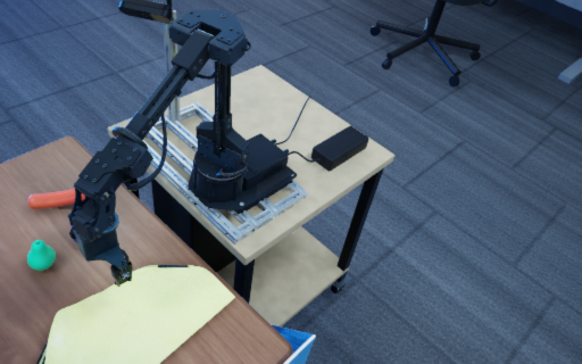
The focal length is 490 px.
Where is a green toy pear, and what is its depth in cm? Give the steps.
Position in the image: (41, 258)
Edges: (30, 246), (49, 265)
Apparent size = √((49 − 30)² + (265 − 246)²) = 27 px
True size ≈ 4.2 cm
Distance = focal length × true size ÷ apparent size = 490 × 4.2 ÷ 27 = 76.2 cm
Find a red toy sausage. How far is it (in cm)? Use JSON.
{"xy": [36, 204], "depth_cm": 87.5}
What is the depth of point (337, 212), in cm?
187.4
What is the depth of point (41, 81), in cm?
221.0
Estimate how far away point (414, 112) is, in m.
2.414
